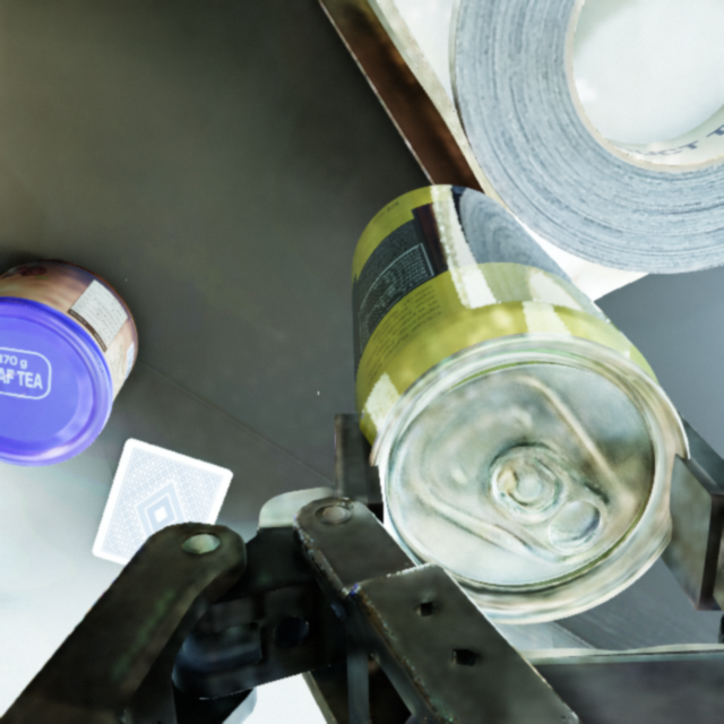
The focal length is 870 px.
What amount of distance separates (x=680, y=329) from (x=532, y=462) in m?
0.348

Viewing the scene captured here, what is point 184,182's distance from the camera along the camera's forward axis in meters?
0.431

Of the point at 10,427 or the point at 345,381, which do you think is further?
the point at 345,381

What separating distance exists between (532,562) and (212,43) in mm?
325

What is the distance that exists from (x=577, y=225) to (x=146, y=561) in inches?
9.27

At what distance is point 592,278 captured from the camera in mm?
363

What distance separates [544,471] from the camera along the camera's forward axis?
14.7cm

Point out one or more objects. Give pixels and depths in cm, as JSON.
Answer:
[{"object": "can", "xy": [579, 434], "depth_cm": 14.5}]

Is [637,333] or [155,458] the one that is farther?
[155,458]

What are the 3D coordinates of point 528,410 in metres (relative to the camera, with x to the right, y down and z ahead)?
(0.028, 0.008, 0.144)

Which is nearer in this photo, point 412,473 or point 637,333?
point 412,473

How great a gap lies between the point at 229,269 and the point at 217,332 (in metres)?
0.036

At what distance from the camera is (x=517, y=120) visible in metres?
0.296

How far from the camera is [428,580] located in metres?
0.100

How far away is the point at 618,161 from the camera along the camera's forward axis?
11.81 inches

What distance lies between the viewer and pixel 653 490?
152 mm

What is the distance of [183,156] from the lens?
42.5 centimetres

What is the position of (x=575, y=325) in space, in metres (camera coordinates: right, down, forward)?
(0.036, -0.006, 0.145)
